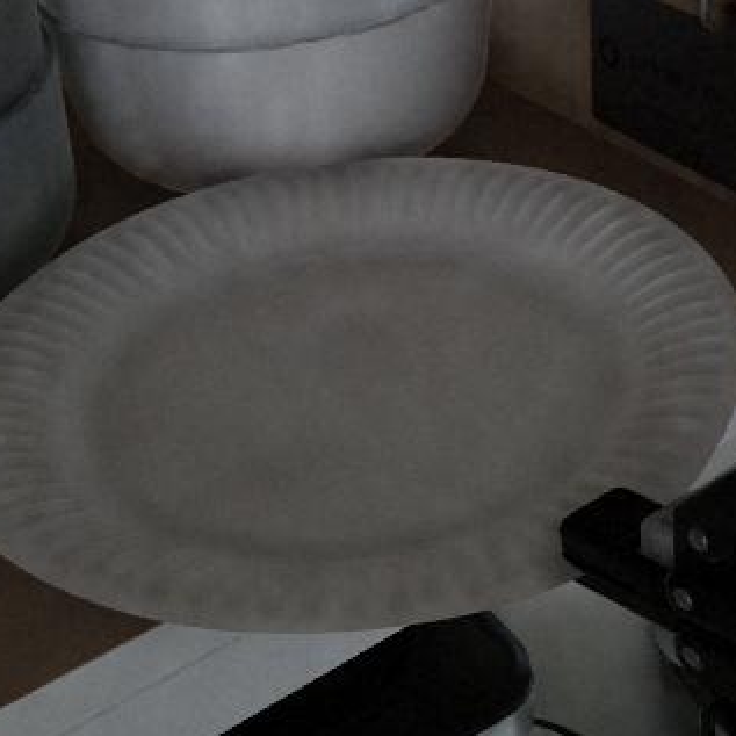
Seen from the camera, the stacked bowls at (x=321, y=87) lies at a depth of 17.4 inches.
The camera sees the white paper plate at (x=321, y=358) at a depth of 15.2 inches.
Between the spot at pixel (x=460, y=607) and the spot at pixel (x=467, y=653), the greater distance from the camera belongs to the spot at pixel (x=467, y=653).
Measured from the camera, the spot at pixel (x=231, y=395) is 14.8 inches away.
The distance separating the white paper plate at (x=321, y=358) and the stacked bowls at (x=321, y=87) is roughly 4.2 inches.
The camera is separated from the spot at pixel (x=635, y=639) by 46.0 inches.
The spot at pixel (x=614, y=414) and the spot at pixel (x=221, y=228) sit about 6.4 inches from each other.
